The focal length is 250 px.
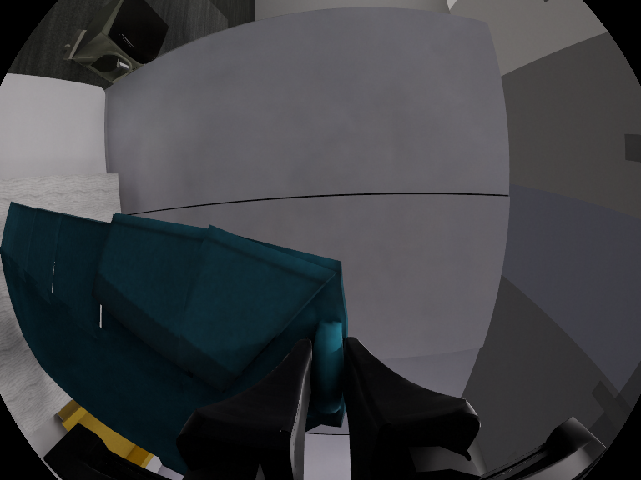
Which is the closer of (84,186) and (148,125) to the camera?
(84,186)

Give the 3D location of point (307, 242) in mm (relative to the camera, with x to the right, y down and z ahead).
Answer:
(-26, 6, 484)

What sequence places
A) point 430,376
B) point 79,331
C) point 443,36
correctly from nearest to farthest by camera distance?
point 79,331 → point 443,36 → point 430,376

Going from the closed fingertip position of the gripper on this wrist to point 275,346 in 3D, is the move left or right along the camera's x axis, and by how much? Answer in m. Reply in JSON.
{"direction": "left", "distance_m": 0.023}

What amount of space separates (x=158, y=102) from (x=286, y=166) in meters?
0.368

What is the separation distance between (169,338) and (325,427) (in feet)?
2.717

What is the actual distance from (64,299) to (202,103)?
46.3 centimetres

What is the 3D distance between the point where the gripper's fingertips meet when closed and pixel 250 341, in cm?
3.5

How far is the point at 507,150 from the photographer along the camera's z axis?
0.385 meters

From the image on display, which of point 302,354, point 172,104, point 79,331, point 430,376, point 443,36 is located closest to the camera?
point 302,354

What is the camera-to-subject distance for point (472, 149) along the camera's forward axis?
39.7cm

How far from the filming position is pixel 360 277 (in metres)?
0.492

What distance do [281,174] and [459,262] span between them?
40.6cm

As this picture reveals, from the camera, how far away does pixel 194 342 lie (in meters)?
0.095

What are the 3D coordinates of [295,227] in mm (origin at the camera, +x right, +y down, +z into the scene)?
(-48, -24, 479)

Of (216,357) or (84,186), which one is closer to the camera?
(216,357)

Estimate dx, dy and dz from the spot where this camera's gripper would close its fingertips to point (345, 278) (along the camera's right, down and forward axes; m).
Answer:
(0.049, 0.027, 0.393)

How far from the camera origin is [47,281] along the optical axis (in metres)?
0.113

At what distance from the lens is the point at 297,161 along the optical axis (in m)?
0.444

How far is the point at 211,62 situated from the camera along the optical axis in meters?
0.394

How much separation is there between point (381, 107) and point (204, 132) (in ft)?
1.187

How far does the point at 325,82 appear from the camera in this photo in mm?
394

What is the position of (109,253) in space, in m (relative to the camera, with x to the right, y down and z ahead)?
(-0.123, 0.008, 0.106)

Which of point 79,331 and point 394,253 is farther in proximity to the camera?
point 394,253

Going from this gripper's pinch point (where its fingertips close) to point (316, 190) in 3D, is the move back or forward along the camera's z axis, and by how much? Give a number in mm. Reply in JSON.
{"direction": "forward", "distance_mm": 353}

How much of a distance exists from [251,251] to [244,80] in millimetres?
459

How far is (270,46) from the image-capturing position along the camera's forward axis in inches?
14.85
